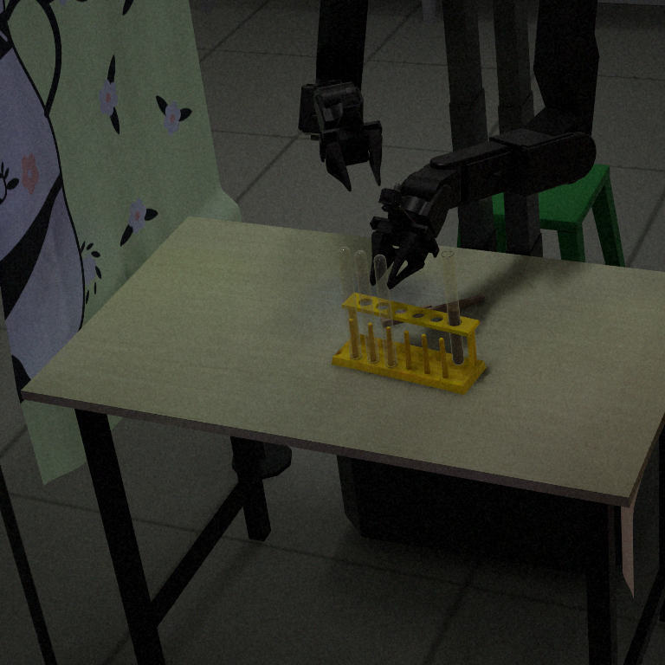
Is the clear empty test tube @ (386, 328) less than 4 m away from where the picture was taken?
Yes
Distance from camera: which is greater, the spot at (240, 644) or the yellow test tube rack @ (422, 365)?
spot at (240, 644)
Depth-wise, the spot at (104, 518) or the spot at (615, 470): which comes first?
spot at (615, 470)
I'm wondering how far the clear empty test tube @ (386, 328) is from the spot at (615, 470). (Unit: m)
0.44
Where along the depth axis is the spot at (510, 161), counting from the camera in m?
2.60
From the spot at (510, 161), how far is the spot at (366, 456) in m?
0.57
